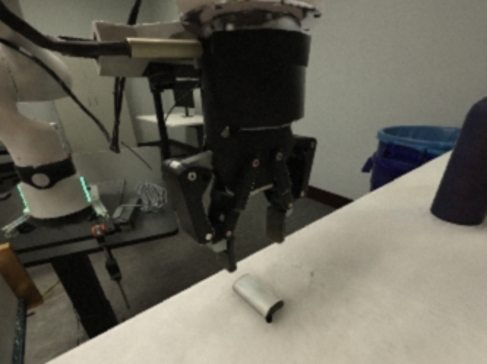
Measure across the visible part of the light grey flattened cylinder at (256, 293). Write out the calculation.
Real size: about 5.3 cm
Endpoints: (239, 277), (276, 312)
Size in the image = sqrt((276 - 239)^2 + (312 - 277)^2) = 51 px
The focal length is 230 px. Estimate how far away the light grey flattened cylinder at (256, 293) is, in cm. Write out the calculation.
Distance from the camera = focal length * real size / size in the image = 230 * 5.3 / 51 = 23.9 cm
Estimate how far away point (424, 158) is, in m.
1.085
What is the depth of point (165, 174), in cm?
14.9
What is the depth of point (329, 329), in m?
0.224
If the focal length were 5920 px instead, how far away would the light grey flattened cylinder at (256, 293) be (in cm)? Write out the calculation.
Distance from the camera = focal length * real size / size in the image = 5920 * 5.3 / 51 = 615.2 cm
